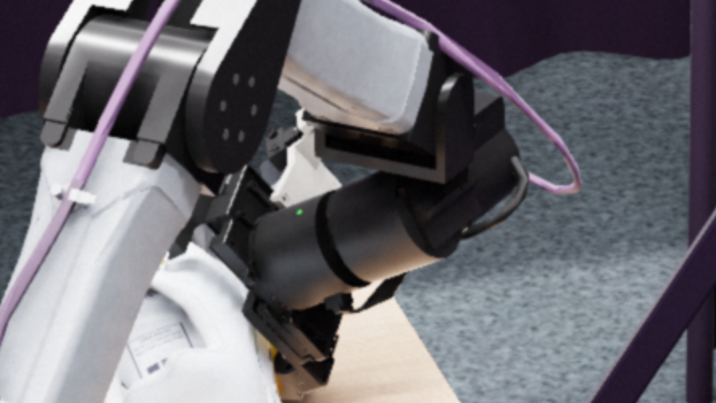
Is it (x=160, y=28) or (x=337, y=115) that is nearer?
(x=160, y=28)

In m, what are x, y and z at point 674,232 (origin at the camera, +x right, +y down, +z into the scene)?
(0.335, 0.033, 3.423)

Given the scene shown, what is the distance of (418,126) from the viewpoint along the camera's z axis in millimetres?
1699

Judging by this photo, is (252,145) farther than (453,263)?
No

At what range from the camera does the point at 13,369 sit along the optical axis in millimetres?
1453

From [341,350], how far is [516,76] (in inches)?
74.81

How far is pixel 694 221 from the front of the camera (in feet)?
9.848

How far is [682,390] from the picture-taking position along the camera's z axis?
10.210ft

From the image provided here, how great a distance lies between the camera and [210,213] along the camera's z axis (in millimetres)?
1800

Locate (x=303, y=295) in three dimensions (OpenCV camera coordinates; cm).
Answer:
(-3.0, 5.2, 179.2)

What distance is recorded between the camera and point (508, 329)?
127.43 inches

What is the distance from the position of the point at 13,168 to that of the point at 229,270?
1856 mm

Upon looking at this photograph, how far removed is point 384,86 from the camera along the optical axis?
5.465 feet

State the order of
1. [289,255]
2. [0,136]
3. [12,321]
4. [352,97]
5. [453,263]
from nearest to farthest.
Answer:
[12,321]
[352,97]
[289,255]
[453,263]
[0,136]

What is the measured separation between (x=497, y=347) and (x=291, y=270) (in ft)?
4.711

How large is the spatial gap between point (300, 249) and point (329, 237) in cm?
1.7

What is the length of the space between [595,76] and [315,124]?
6.898 ft

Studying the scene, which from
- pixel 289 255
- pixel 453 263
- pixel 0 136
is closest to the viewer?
pixel 289 255

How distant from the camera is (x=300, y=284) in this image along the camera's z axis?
1.785 meters

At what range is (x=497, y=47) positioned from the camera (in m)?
3.798

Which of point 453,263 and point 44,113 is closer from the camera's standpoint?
point 44,113

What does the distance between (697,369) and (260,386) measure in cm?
138.1

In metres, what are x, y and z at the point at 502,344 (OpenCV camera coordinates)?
(0.143, 0.141, 3.209)
